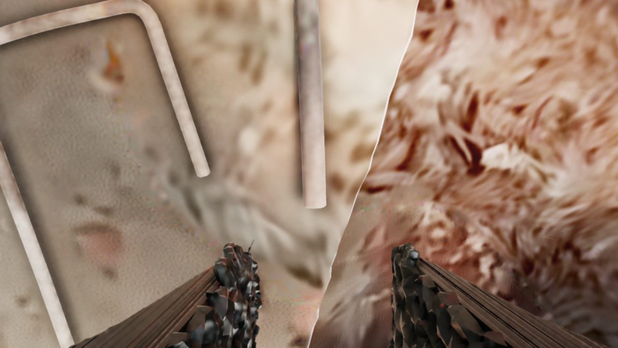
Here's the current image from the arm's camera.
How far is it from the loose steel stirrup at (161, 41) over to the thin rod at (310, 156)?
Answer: 6.6 cm
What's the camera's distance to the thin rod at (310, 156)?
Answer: 15.6 cm
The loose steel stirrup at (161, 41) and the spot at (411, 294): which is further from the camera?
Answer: the loose steel stirrup at (161, 41)
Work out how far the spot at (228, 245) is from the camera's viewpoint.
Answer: 6.4 cm
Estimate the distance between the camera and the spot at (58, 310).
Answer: 17.6 cm
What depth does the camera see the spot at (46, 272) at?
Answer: 17.1 cm
